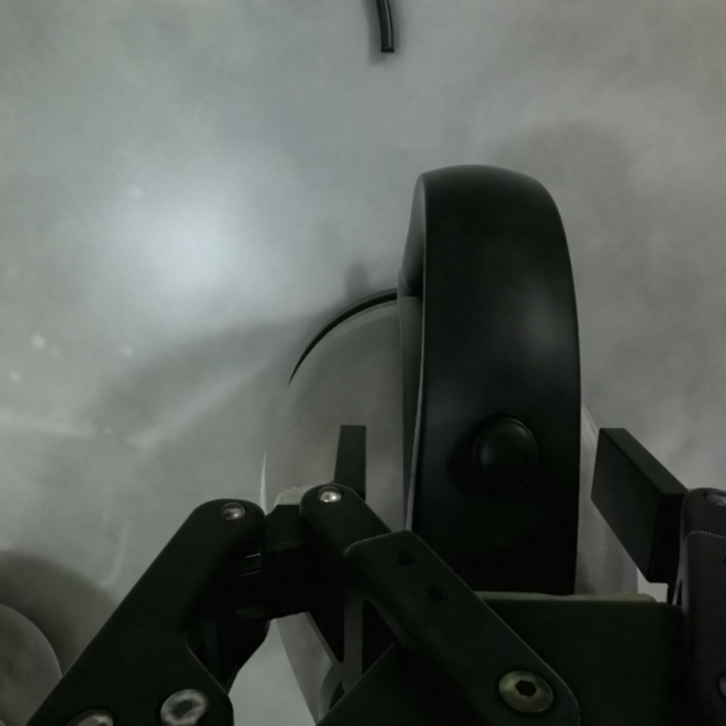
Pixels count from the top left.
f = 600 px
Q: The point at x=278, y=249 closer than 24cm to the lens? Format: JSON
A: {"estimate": false}
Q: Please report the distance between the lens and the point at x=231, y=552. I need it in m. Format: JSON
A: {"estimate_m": 0.103}
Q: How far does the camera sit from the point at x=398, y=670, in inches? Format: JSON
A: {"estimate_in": 3.1}
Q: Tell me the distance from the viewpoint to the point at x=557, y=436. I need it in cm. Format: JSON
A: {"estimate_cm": 13.4}
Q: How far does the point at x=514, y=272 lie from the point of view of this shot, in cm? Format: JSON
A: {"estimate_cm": 13.4}
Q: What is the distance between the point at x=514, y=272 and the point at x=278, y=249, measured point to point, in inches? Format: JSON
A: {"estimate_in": 8.9}
